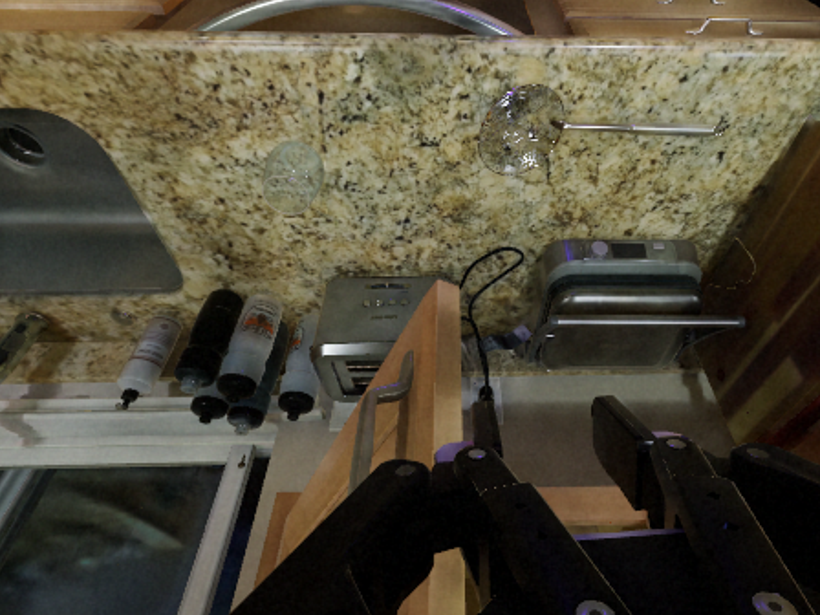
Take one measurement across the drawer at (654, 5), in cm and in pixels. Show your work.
Real size ≈ 48.0 cm
Opposite edges: (554, 7), (814, 3)
Size in the image = √((814 − 554)² + (7 − 3)²) = 260 px
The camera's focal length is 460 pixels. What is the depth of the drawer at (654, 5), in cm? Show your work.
Depth = focal length × real size / size in the image = 460 × 48.0 / 260 = 84.9 cm
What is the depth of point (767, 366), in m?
0.801
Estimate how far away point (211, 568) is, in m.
0.841
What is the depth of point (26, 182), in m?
1.021
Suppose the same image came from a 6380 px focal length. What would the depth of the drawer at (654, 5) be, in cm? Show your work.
Depth = focal length × real size / size in the image = 6380 × 48.0 / 260 = 1177.8 cm
